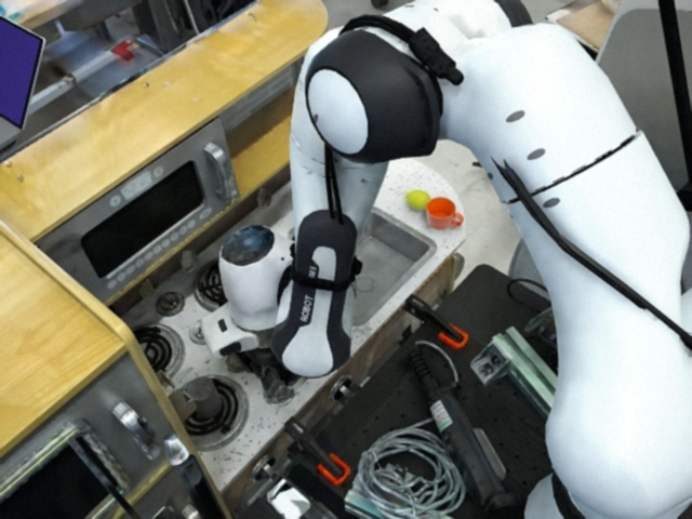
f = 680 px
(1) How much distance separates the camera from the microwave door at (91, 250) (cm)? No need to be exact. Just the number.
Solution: 92
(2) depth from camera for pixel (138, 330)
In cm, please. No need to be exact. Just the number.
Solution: 121
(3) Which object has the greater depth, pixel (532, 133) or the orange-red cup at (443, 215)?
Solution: orange-red cup at (443, 215)
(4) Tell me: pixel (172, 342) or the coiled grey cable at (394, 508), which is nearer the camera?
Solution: coiled grey cable at (394, 508)
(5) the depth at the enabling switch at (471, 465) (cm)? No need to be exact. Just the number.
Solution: 85
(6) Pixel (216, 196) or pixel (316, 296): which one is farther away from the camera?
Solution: pixel (216, 196)
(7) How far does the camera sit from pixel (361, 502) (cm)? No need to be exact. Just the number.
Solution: 82
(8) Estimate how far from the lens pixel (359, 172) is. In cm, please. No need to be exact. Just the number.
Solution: 68
